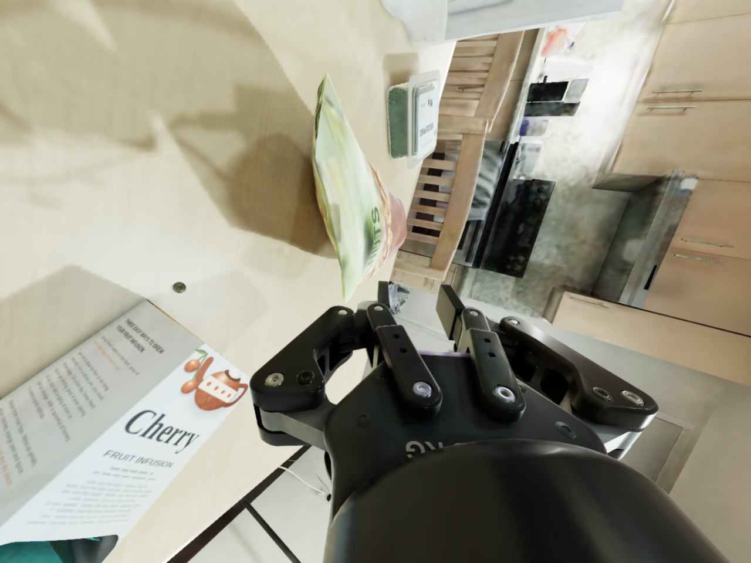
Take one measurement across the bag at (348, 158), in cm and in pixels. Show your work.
Real size ≈ 22.0 cm
Opposite edges: (326, 72), (378, 270)
Size in pixels = sqrt((378 - 326)^2 + (270 - 72)^2) = 205 px
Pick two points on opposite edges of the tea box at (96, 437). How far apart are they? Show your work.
Real size ≈ 10.8 cm
Opposite edges: (29, 380), (161, 492)
Size in pixels = sqrt((161 - 29)^2 + (492 - 380)^2) = 173 px
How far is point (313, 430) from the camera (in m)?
0.073
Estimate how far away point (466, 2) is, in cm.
38.4
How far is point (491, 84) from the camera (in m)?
0.697
